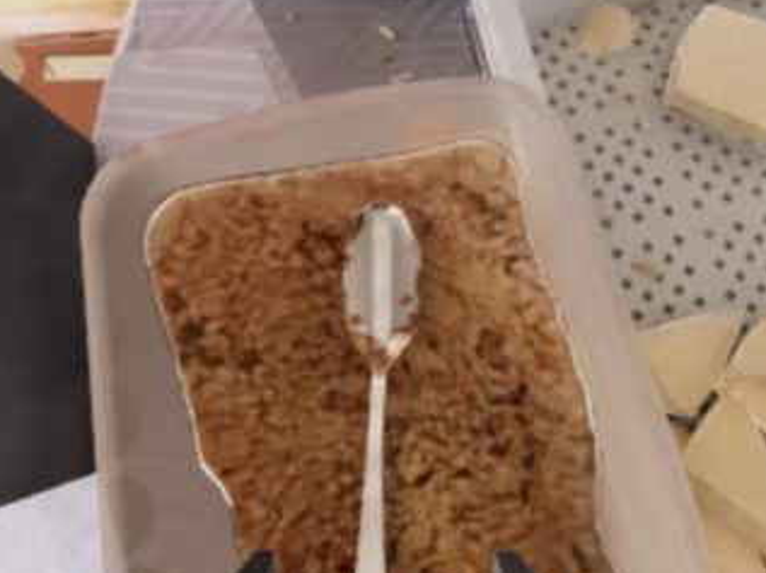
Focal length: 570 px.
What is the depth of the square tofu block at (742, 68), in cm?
24.3
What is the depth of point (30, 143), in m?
0.208
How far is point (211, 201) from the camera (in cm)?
19.3
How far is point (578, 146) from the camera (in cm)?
25.2
